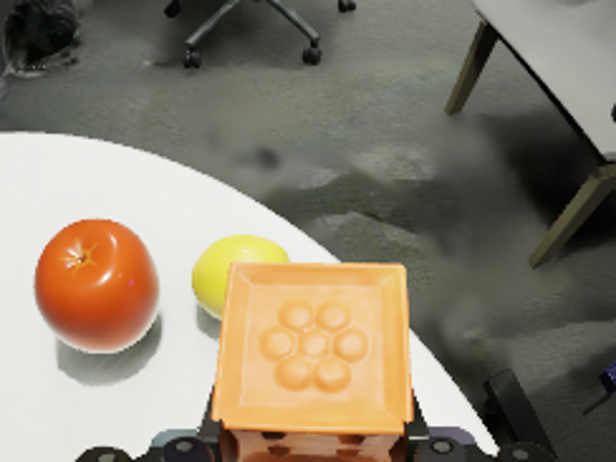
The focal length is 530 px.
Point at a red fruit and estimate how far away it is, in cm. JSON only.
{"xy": [117, 304], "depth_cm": 26.3}
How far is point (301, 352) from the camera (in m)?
0.15
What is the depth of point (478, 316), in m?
1.17
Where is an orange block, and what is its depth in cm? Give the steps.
Location: (319, 326)
Endpoints: (217, 363), (410, 367)
Size in the image = √((410 − 217)² + (367 − 363)²) = 193 px
Actual size ≈ 5.4 cm
Depth = focal length × actual size / size in the image = 530 × 5.4 / 193 = 14.8 cm
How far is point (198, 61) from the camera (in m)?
1.61
